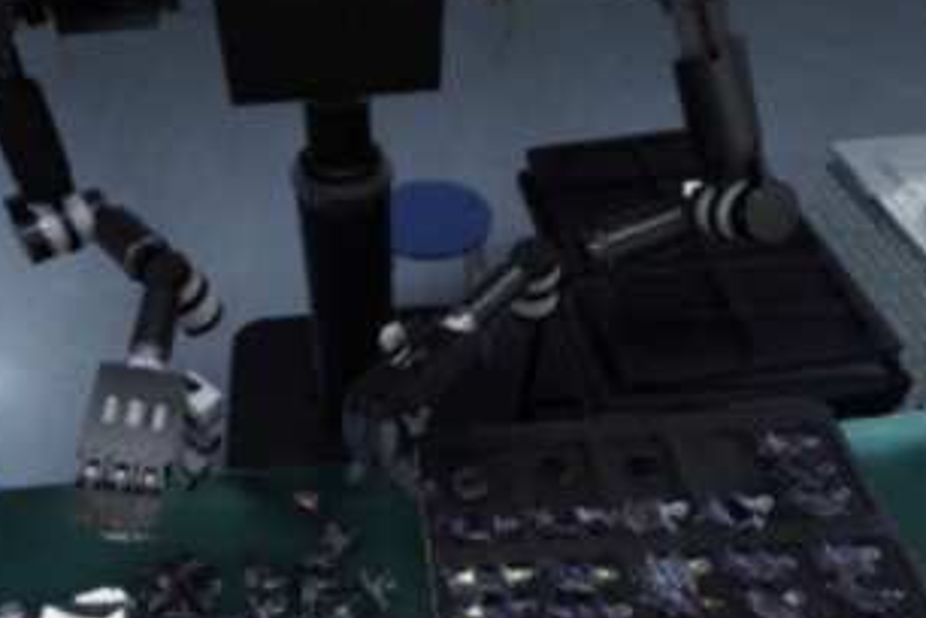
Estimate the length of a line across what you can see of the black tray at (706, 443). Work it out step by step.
True size ≈ 59.9 cm
Edge pixels: (430, 578), (907, 542)
Size in the image = sqrt((907 - 430)^2 + (578 - 542)^2) = 478 px
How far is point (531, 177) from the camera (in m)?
1.47
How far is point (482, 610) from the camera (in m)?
0.89
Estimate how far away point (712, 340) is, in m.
1.16
